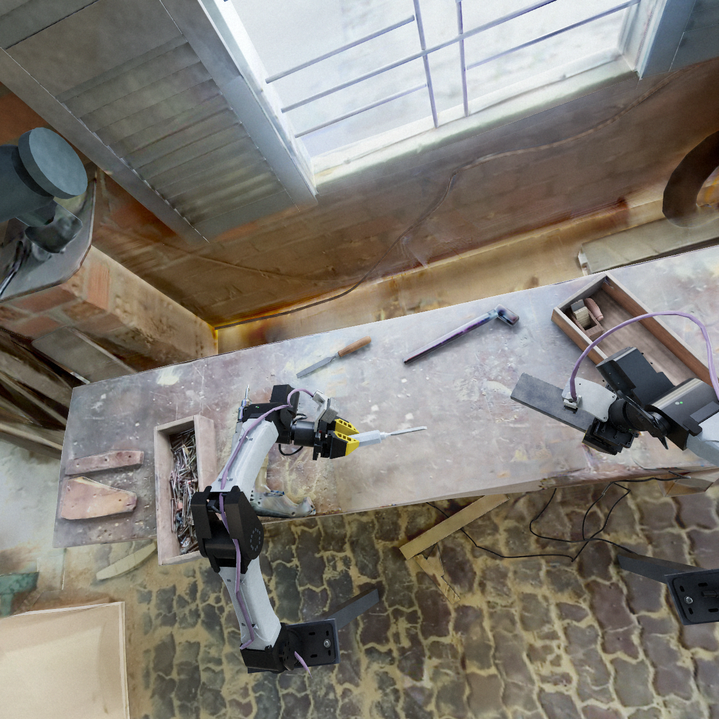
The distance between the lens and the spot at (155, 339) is 5.7 ft.
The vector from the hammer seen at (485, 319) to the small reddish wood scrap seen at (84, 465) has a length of 3.9 ft.
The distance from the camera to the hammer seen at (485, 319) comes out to 3.4 ft.
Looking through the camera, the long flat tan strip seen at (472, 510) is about 5.1 ft away.
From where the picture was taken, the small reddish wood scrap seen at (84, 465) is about 4.1 ft away.
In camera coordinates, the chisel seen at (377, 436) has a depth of 3.2 ft.
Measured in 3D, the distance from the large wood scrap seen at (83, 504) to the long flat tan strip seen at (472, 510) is 4.0 ft.
